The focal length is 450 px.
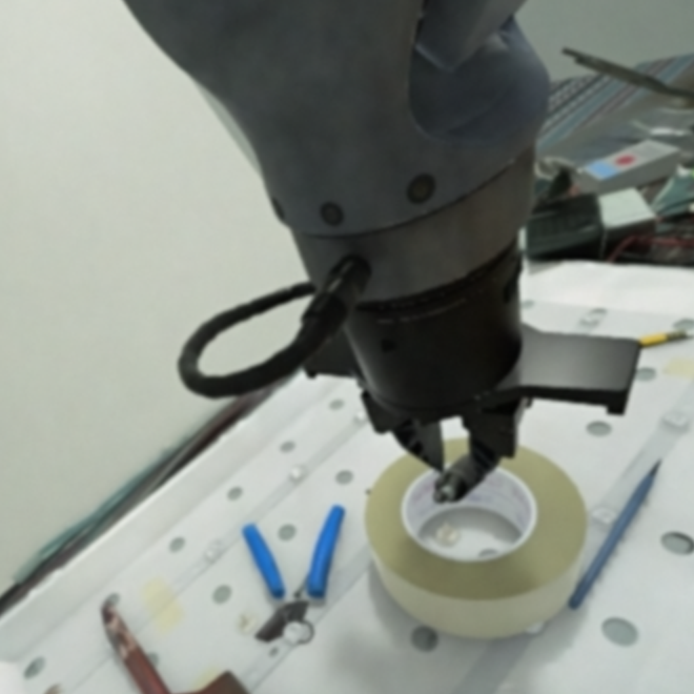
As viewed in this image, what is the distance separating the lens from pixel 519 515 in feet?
1.05

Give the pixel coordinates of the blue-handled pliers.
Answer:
(288, 612)

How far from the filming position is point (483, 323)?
172 mm

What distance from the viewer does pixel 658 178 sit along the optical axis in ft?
2.56

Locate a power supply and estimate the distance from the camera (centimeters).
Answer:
(593, 216), 61.9 centimeters

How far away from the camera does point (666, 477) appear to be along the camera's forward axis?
34.7 cm

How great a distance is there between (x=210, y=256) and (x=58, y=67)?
0.876 ft

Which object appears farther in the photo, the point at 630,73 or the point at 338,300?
the point at 630,73

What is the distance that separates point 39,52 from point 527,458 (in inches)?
26.86

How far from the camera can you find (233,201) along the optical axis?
2.155ft

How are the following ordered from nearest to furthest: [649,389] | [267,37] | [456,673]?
[267,37] → [456,673] → [649,389]

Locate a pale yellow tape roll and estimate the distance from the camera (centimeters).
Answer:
(498, 595), 24.1 centimeters

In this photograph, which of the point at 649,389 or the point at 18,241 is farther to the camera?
the point at 18,241

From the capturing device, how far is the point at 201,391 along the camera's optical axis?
0.12m

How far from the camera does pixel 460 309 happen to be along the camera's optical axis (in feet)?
0.54

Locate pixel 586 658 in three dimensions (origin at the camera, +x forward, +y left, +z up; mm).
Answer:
(248, -135, -184)

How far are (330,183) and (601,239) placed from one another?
529 millimetres

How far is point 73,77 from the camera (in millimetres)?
585

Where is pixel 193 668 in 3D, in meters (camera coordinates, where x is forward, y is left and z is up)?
(0.266, 0.113, -0.238)

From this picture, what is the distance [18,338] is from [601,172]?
2.600 feet
